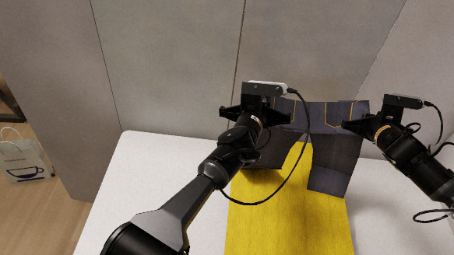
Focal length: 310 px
How wide does the paper bag located at column 15, row 158 measure? -> ~23 centimetres.
What's the depth to the paper bag located at column 15, row 158? -> ~154 centimetres.
What is the real-world size of the paper bag located at column 15, row 158 at its longest? -> ~33 centimetres.
